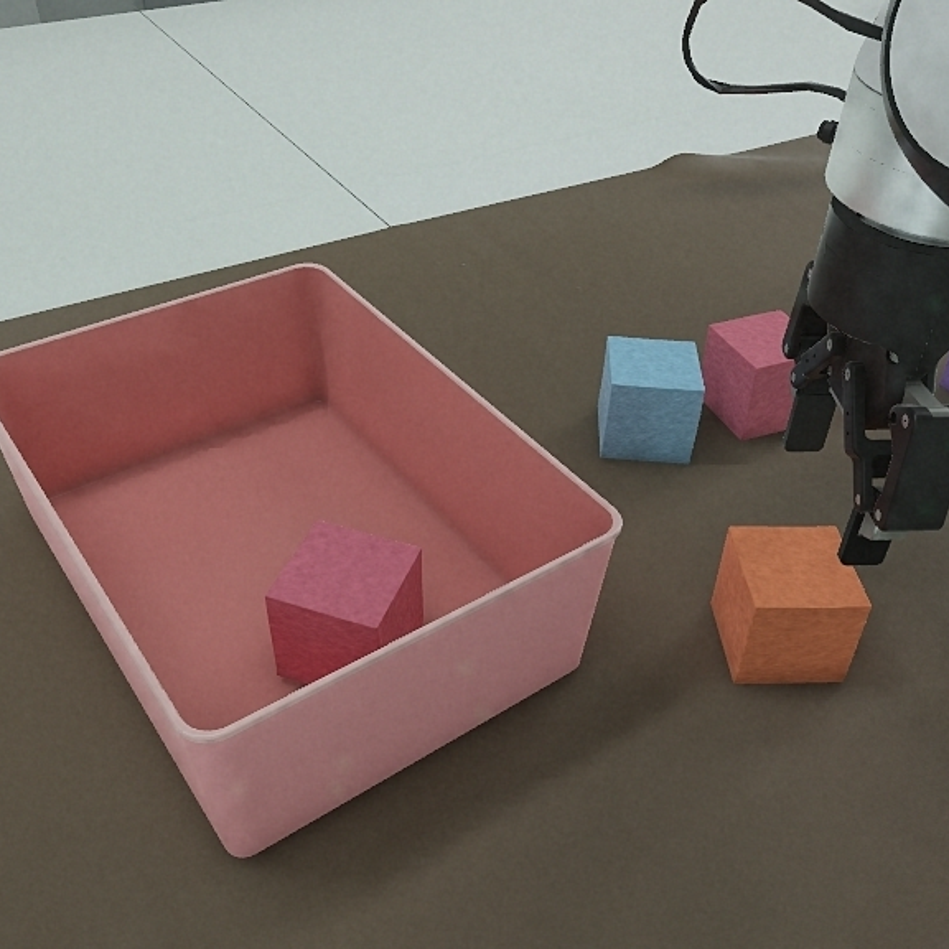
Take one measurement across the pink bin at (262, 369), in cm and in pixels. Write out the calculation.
Actual span ≈ 24.1 cm
Edges: (92, 620), (480, 396)
Apparent span = √((480 - 92)² + (620 - 396)²) = 448 px
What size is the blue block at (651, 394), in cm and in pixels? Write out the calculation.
Actual span ≈ 8.5 cm
Edges: (647, 460), (655, 339)
Apparent span = √((655 - 647)² + (460 - 339)²) = 121 px
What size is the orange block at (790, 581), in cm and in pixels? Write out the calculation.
Actual span ≈ 8.6 cm
Edges: (789, 527), (792, 683)
Apparent span = √((792 - 789)² + (683 - 527)²) = 156 px
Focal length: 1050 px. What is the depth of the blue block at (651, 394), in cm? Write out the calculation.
Depth = focal length × actual span / apparent span = 1050 × 8.5 / 121 = 73.8 cm
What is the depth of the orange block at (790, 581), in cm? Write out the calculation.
Depth = focal length × actual span / apparent span = 1050 × 8.6 / 156 = 57.9 cm
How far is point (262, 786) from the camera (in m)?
0.457
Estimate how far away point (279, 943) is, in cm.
45.9
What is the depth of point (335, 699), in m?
0.449
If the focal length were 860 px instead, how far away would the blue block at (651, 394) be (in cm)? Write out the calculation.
Depth = focal length × actual span / apparent span = 860 × 8.5 / 121 = 60.4 cm
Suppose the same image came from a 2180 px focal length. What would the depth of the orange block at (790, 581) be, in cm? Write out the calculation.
Depth = focal length × actual span / apparent span = 2180 × 8.6 / 156 = 120.2 cm
